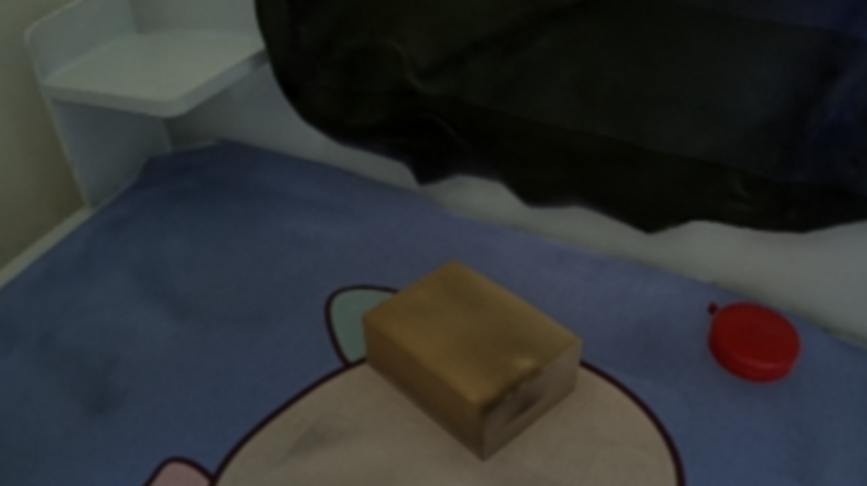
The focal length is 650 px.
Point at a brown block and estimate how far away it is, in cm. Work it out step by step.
Pixel: (418, 339)
Opposite edges: (400, 291), (545, 412)
Span in pixels = sqrt((545 - 400)**2 + (412 - 291)**2) = 189 px
True span ~ 9.3 cm
Depth = focal length * true span / span in pixels = 650 * 9.3 / 189 = 32.0 cm
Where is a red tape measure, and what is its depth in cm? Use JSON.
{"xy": [738, 352], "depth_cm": 29.6}
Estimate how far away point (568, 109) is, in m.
0.31
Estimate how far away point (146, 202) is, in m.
0.50
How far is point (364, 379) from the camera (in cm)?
33.5
